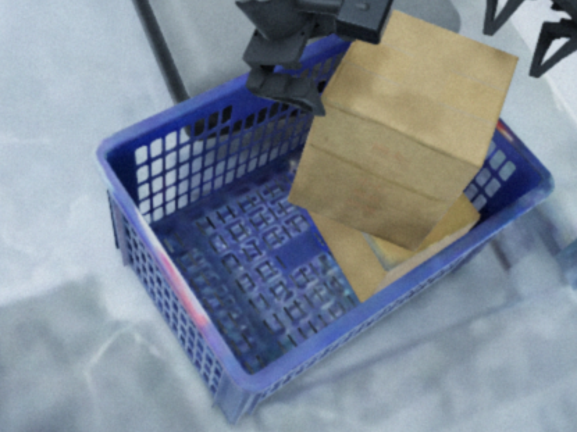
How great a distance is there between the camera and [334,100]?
736 mm

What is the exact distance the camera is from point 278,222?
43.01 inches

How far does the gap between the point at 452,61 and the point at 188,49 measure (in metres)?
0.40

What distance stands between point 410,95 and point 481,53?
4.46 inches

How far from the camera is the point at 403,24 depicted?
79.6 centimetres

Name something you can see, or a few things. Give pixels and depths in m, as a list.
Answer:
- blue plastic crate (121,175): 0.880 m
- large brown cardboard parcel (395,140): 0.746 m

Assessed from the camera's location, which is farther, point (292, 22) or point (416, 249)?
point (416, 249)

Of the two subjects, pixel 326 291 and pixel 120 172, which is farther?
pixel 326 291

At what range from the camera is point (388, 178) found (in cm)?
80.8

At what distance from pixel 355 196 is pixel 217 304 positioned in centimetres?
28.2

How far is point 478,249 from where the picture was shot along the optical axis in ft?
3.39

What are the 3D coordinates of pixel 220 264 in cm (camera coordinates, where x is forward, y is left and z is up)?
(104.6, 10.2, -7.3)

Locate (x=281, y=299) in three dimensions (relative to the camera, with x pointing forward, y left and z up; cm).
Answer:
(103.7, 1.0, -12.3)

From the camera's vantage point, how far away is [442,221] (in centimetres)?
97.5

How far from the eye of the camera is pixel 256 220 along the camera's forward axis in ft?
3.57

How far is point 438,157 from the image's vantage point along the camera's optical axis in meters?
0.74

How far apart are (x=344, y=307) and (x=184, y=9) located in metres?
0.50

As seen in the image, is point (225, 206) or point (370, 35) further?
point (225, 206)
